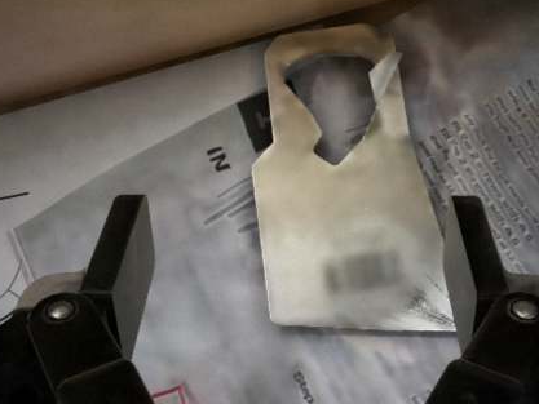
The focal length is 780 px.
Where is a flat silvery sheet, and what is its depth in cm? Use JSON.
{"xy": [325, 262], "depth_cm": 24.1}
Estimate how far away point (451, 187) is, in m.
0.260
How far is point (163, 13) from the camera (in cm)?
24.1
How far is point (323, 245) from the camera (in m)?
0.243
